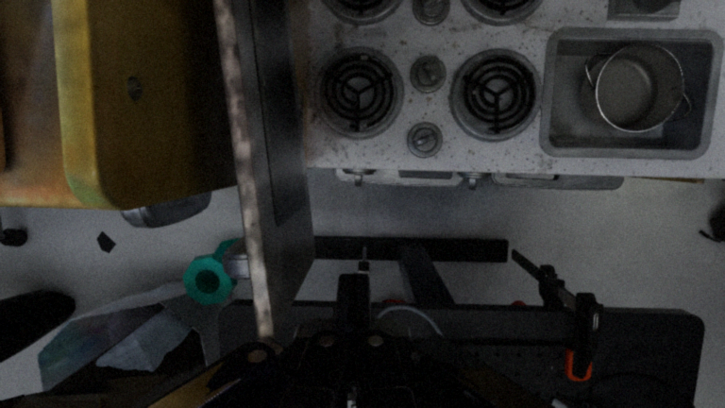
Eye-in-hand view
<question>What distance is there between the metal pot seen at (x=632, y=106) and the door seen at (x=276, y=275)?</question>
<answer>67.7 centimeters</answer>
<question>What distance is there between point (x=326, y=346) and point (x=384, y=72)?</question>
<answer>50.1 centimeters</answer>
<question>What distance is there between point (x=444, y=250) and point (x=284, y=18)?</question>
<answer>94.8 centimeters</answer>
<question>What distance is there between point (x=391, y=278) and point (x=170, y=404)?</question>
<answer>113.4 centimeters</answer>
<question>Tell me the distance between the camera and the metal pot seen at (x=632, y=106).</question>
<answer>63.5 centimeters</answer>
<question>How far is point (x=444, y=250) from me, looking through this camera?</question>
<answer>115.1 centimeters</answer>
<question>Nearer to camera: point (x=330, y=393), or the door seen at (x=276, y=275)?</question>
<answer>point (x=330, y=393)</answer>
